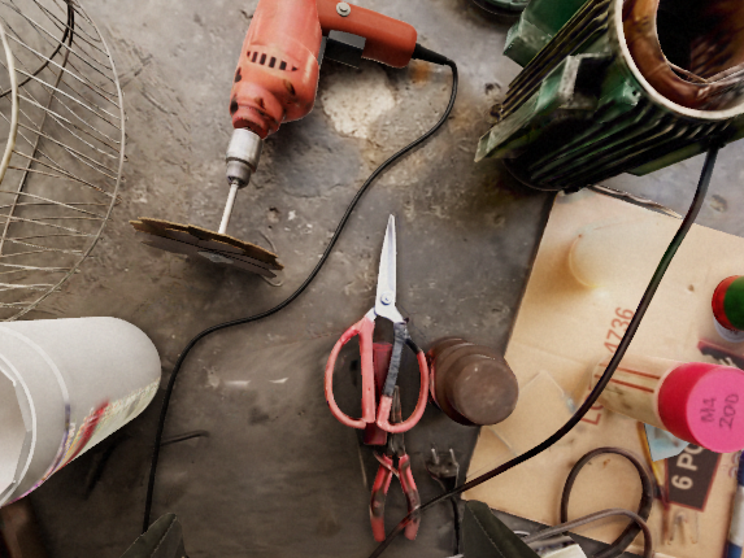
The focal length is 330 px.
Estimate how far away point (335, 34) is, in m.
0.336
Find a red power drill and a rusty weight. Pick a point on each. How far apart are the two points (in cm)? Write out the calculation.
Red power drill: pixel (282, 34), depth ≈ 30.8 cm
Rusty weight: pixel (475, 389), depth ≈ 30.7 cm
Offset in the image plane ≈ 37.7 cm
Depth offset = 30.8 - 30.7 = 0.1 cm
Total distance = √(offset in the image plane² + depth offset²) = √(37.7² + 0.1²) = 37.7 cm
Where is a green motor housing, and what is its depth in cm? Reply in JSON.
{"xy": [616, 100], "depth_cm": 22.9}
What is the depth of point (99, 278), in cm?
35.6
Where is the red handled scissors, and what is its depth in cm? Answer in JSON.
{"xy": [369, 396], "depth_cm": 32.5}
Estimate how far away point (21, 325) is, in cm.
23.7
